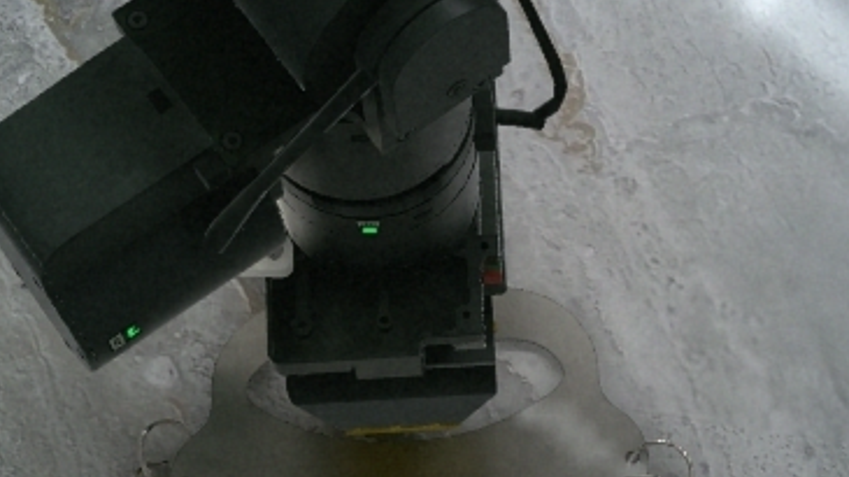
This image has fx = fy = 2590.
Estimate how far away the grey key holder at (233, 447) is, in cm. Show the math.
True span ≈ 15.2 cm
Opposite edges: (139, 466), (632, 420)
Span in the image = √((632 - 139)² + (466 - 420)²) = 495 px
Depth = focal length × true span / span in the image = 2590 × 15.2 / 495 = 79.5 cm
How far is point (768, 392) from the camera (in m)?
0.803
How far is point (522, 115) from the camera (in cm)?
68.2
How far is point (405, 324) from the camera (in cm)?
70.8
